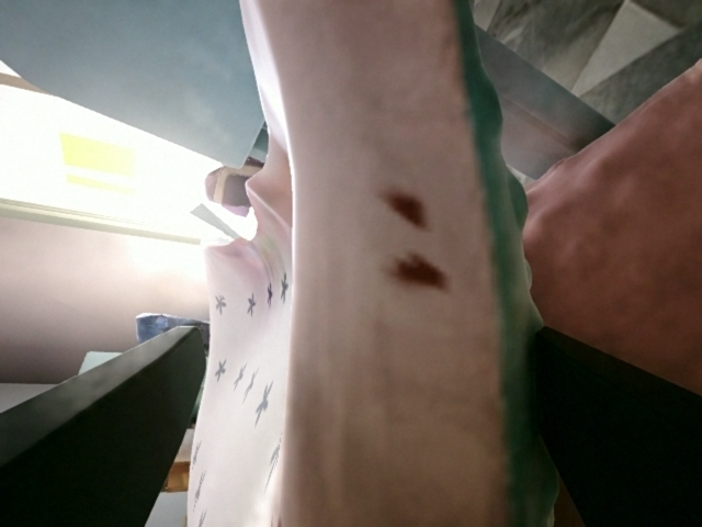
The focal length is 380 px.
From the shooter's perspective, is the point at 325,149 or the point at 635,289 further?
the point at 635,289

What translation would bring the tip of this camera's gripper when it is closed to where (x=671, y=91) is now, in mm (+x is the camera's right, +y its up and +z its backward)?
(98, 70, -39)

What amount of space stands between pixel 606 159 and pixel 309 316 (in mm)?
114

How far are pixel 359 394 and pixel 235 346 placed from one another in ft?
0.94

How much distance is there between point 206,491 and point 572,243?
0.23 metres

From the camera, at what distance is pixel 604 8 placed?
21.61 inches

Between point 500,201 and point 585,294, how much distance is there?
0.217ft

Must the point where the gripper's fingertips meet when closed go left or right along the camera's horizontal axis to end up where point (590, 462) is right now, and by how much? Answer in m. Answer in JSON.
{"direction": "right", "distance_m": 0.034}

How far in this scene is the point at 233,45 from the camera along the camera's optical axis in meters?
0.15

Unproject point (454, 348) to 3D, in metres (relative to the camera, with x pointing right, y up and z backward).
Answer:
(0.016, -0.013, -0.058)

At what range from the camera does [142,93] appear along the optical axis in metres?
0.24

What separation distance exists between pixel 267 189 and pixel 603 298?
13.2cm

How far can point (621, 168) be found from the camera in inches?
4.57

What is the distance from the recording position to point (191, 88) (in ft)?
0.68

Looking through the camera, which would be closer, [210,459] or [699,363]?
[699,363]

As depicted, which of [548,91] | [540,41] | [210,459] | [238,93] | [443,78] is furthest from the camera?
[540,41]

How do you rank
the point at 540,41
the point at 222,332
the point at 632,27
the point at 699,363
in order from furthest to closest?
the point at 540,41
the point at 632,27
the point at 222,332
the point at 699,363

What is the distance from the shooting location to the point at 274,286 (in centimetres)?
25.8

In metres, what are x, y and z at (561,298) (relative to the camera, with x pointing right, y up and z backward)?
(0.063, -0.010, -0.113)

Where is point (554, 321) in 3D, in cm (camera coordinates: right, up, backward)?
(6.0, -1.7, -11.2)

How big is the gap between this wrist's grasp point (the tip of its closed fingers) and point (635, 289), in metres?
0.08

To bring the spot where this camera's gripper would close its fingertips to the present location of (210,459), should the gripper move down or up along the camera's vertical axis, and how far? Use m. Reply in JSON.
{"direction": "down", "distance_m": 0.116}

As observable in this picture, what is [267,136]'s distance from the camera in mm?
300

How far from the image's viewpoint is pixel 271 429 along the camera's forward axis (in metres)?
0.16

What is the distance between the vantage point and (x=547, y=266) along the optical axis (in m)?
0.12

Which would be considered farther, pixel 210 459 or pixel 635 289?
pixel 210 459

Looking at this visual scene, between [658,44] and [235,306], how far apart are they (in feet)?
1.96
